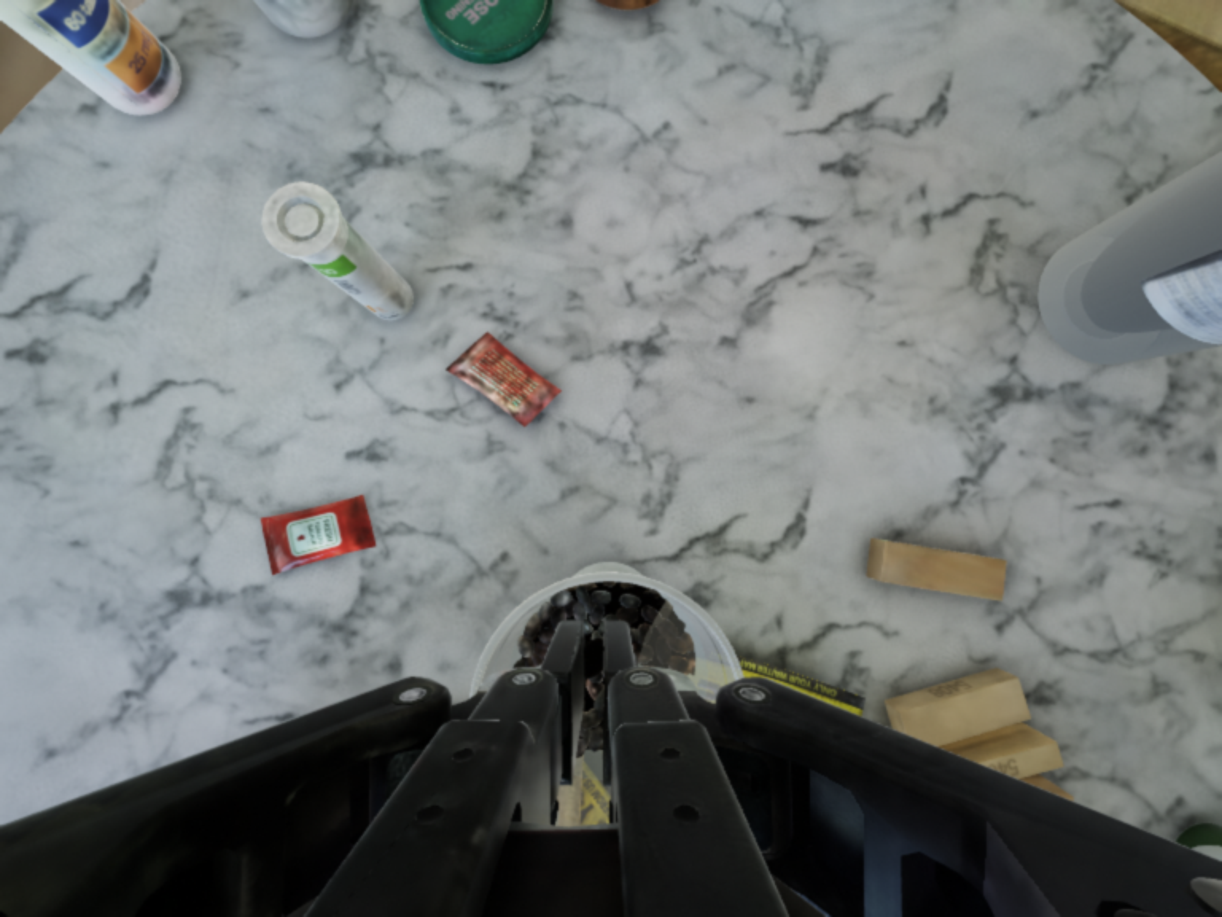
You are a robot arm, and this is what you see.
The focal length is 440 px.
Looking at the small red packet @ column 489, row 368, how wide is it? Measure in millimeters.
~31 mm.
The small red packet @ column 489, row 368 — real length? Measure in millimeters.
~62 mm.
